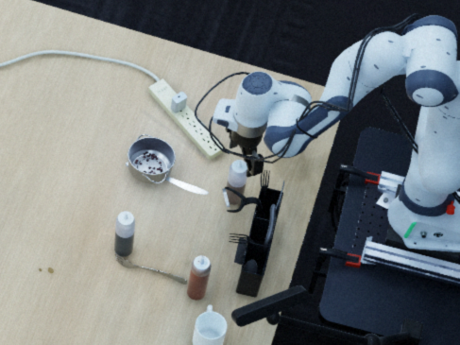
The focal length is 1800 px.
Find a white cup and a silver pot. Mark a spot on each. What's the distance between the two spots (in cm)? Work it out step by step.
White cup: pixel (210, 326), depth ≈ 439.4 cm
Silver pot: pixel (137, 171), depth ≈ 459.0 cm
Offset across the image ≈ 41.4 cm
Depth offset = 459.0 - 439.4 = 19.6 cm
Distance = √(offset across the image² + depth offset²) = √(41.4² + 19.6²) = 45.8 cm
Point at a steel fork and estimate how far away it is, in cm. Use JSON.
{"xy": [168, 275], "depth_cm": 447.7}
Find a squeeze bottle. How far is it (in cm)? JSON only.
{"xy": [197, 290], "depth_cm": 440.9}
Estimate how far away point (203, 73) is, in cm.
484.0
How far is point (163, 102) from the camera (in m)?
4.75
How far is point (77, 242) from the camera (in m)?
4.52
